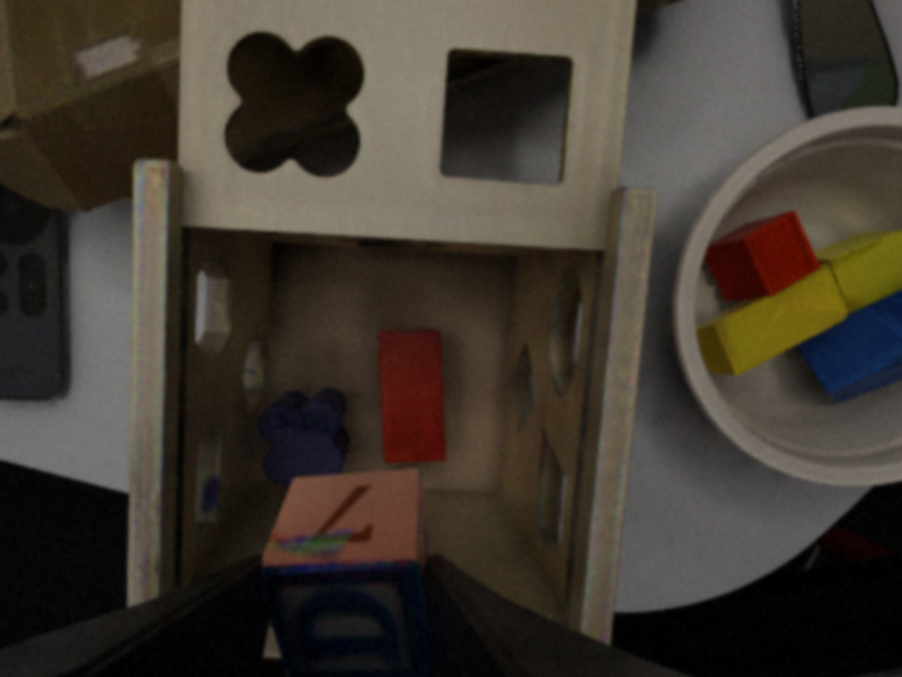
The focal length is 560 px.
### How far from the camera would you say the red block near (419, 382) is? [centimetres] Round it. Spell it out.
Twenty-five centimetres.

### Before I pick it up, is the red block near (419, 382) wider than 5 centimetres? (yes/no)
No.

### Compute the real length of the red block near (419, 382). [centimetres] Round it. Spell it out.
Six centimetres.

